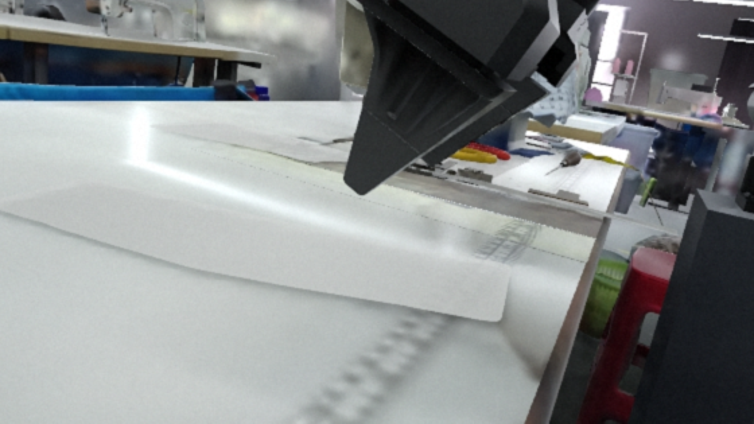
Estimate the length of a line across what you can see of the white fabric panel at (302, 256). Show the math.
Physical span: about 24.0 cm
Edge pixels: (9, 195), (505, 298)
Span in the image = sqrt((505 - 9)^2 + (298 - 195)^2) = 507 px
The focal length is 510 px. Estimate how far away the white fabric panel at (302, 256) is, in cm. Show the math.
Depth = focal length * physical span / span in the image = 510 * 24.0 / 507 = 24.1 cm
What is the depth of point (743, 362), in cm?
53.2
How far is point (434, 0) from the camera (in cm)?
13.2
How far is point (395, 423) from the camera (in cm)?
13.7
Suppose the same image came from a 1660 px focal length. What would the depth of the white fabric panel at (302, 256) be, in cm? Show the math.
Depth = focal length * physical span / span in the image = 1660 * 24.0 / 507 = 78.6 cm
